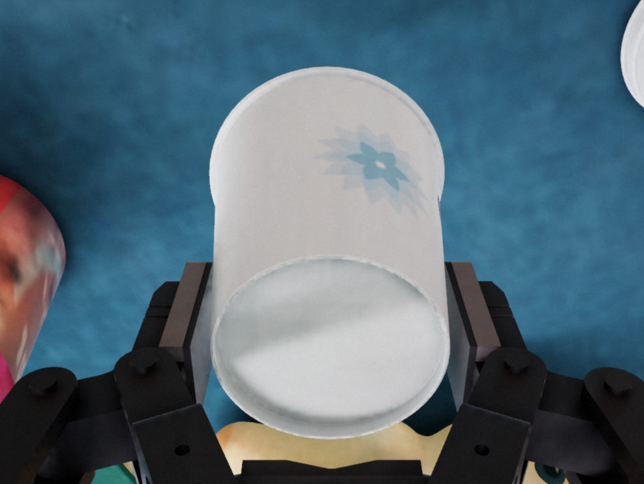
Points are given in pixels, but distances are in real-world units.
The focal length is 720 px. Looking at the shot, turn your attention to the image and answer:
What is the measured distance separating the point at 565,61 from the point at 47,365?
326mm

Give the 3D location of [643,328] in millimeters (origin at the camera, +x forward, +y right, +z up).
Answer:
(402, 178, -48)

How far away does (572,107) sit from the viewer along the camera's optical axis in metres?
0.338

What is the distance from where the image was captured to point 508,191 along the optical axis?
0.360 meters

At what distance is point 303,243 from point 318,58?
197 millimetres

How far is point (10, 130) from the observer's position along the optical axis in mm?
349

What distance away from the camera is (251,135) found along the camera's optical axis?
20.0 cm

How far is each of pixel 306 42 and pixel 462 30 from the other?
0.229 feet

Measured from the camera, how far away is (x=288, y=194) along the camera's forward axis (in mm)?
166

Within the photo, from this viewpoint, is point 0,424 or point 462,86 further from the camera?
point 462,86

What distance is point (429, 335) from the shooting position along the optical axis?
16.3cm

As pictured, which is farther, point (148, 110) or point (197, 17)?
point (148, 110)

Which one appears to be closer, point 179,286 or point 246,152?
point 179,286

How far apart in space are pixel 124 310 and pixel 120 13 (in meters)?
0.163

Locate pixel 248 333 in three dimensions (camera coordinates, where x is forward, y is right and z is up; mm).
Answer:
(163, -16, -21)

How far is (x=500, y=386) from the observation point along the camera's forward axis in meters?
0.140

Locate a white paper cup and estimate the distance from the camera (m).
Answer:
[337,270], 0.153 m

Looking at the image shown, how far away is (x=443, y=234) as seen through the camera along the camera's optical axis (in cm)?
37.4
